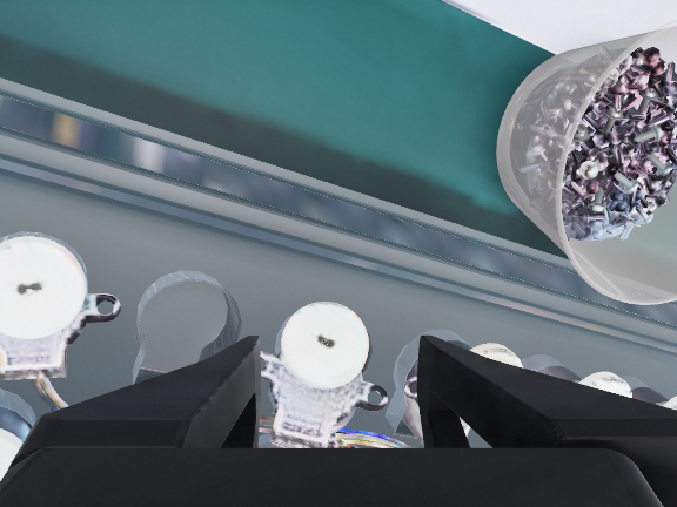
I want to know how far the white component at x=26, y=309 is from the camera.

Roughly 14.3 centimetres.

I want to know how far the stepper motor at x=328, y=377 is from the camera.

Roughly 17.2 centimetres.

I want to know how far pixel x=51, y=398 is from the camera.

Roughly 16.5 centimetres.

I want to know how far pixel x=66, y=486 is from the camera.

Roughly 7.2 centimetres.

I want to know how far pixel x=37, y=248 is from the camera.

Roughly 14.0 centimetres.

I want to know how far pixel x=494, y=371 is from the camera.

Roughly 11.3 centimetres.

